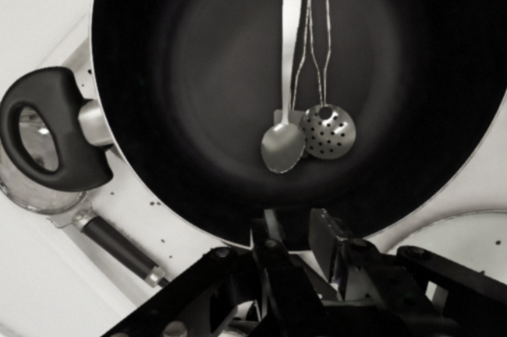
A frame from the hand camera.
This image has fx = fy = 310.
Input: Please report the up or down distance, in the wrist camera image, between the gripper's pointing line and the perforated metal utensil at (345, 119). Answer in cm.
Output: up 4.5
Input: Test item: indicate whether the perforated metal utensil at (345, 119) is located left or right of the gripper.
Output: right
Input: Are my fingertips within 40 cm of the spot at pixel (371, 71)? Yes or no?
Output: Yes.
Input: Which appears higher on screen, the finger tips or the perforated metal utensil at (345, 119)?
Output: The perforated metal utensil at (345, 119).
